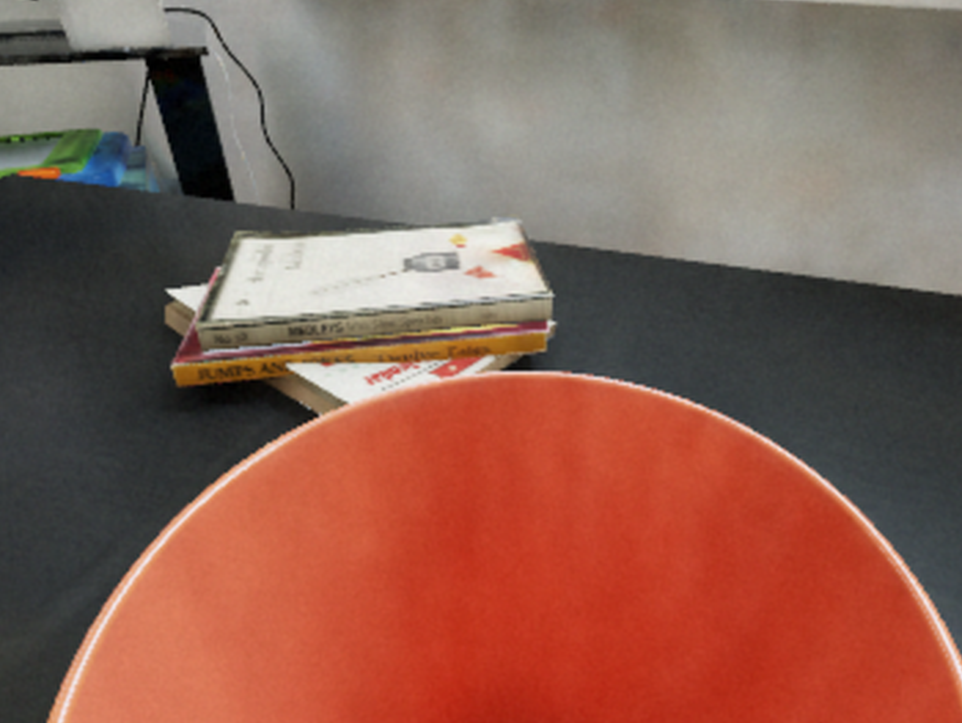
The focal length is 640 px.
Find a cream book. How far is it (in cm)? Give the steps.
Pixel: (446, 262)
Opposite edges: (209, 293), (538, 264)
Size in the image = √((538 − 209)² + (293 − 264)²) = 330 px
True size ≈ 17.6 cm
Depth = focal length × true size / size in the image = 640 × 17.6 / 330 = 34.1 cm
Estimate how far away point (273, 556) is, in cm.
7.9
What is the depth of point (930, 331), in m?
0.39
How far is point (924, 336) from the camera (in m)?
0.39
